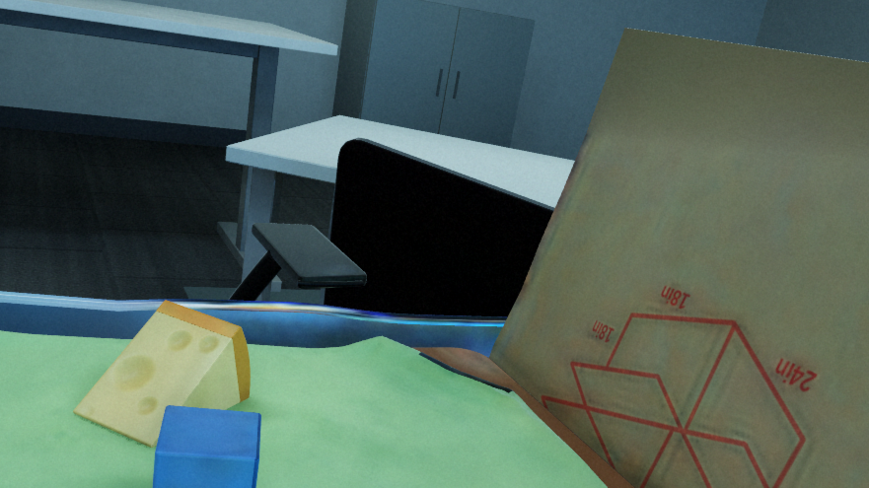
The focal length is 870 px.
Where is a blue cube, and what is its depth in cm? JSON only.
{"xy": [225, 480], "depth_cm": 24.4}
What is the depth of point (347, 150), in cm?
108.5
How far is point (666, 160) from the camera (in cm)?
35.1
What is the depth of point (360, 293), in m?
1.141
